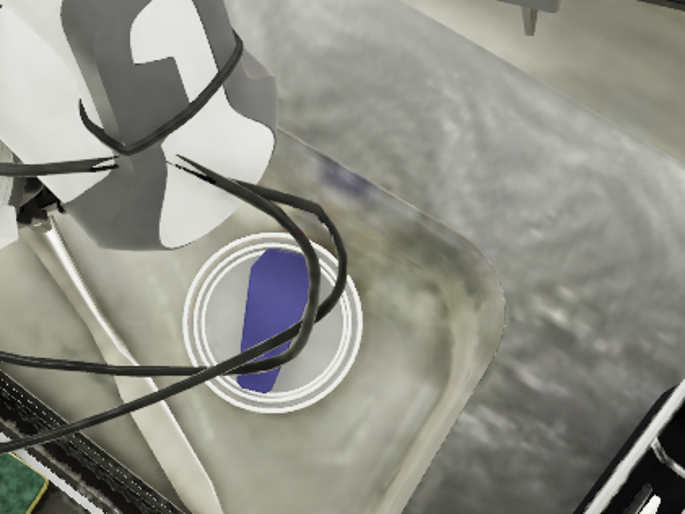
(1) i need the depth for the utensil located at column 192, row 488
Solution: 165 centimetres
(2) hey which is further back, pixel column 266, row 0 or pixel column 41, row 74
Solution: Pixel column 266, row 0
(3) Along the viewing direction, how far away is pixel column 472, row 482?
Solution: 150 centimetres
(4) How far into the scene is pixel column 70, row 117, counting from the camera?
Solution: 130 centimetres
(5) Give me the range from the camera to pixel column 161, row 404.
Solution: 165 centimetres
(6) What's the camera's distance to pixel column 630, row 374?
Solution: 149 centimetres
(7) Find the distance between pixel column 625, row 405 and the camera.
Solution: 149 centimetres
